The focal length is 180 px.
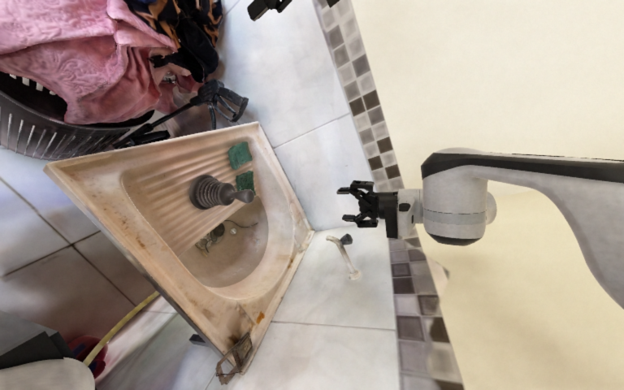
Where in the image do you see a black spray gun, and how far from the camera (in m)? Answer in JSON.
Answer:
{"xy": [213, 96], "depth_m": 0.683}

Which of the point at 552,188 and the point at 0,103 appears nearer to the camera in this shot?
the point at 552,188

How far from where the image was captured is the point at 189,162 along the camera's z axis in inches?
20.37

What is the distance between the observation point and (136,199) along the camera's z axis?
1.332ft

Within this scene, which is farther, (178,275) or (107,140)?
(107,140)

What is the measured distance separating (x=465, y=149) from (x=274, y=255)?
0.72m

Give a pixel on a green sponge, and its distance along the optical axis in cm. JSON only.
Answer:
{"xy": [241, 149], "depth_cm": 67.5}

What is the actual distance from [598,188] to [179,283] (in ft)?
2.08

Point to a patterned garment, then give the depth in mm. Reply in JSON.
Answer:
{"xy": [206, 15], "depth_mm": 586}

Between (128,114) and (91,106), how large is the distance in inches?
3.68

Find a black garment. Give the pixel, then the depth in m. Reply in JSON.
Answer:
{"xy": [202, 49], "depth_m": 0.608}

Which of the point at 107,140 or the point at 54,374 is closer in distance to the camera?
the point at 54,374

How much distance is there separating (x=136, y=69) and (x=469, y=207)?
894 mm

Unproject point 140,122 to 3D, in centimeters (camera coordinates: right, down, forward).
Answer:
(-70.7, -30.1, 74.5)

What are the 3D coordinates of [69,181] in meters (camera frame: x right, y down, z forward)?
(-0.403, -0.022, 0.299)

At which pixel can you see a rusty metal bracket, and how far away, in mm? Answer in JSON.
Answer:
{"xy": [240, 358], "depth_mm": 455}

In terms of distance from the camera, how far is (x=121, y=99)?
513 millimetres

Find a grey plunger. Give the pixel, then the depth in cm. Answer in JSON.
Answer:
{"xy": [224, 195], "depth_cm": 52.0}

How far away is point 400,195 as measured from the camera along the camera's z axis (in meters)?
0.44

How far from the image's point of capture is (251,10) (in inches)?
13.05

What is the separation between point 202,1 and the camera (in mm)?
542

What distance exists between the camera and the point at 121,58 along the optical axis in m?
0.46

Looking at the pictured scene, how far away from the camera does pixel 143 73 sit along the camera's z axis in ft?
1.75
